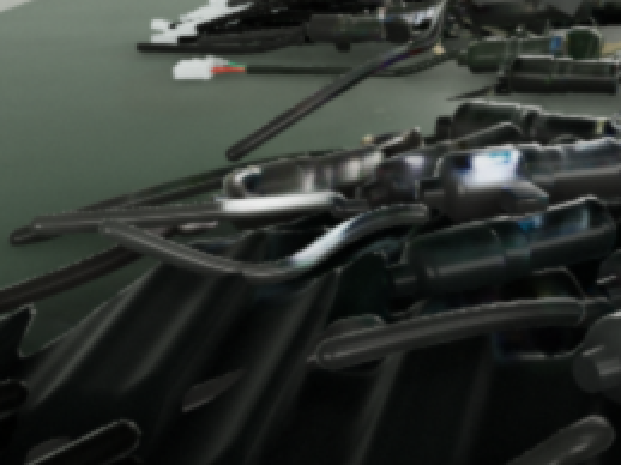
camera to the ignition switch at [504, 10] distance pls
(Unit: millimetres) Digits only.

468

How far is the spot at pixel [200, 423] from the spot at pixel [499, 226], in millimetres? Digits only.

97

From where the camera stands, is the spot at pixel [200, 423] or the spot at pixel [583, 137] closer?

spot at pixel [200, 423]

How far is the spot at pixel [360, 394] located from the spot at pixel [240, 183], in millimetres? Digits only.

89

